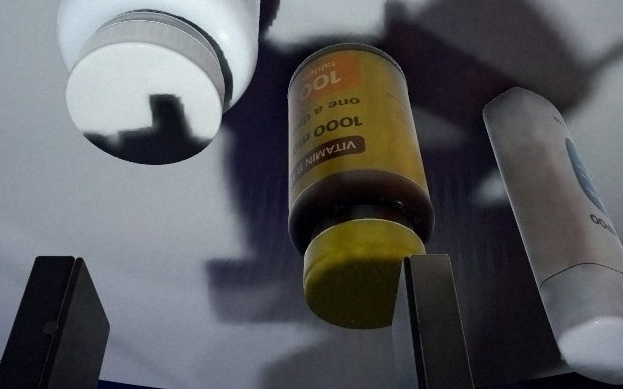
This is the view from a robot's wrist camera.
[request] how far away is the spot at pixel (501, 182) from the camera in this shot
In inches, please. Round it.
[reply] Roughly 13 inches
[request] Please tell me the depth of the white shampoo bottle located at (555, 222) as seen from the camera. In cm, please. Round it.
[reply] Roughly 23 centimetres
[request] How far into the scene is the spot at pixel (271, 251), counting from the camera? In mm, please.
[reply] Roughly 362 millimetres
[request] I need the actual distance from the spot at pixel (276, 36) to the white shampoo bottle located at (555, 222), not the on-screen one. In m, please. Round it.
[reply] Roughly 0.13 metres
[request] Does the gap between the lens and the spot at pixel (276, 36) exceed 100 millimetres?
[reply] Yep
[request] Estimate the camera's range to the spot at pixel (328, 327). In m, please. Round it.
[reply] Roughly 0.42 metres
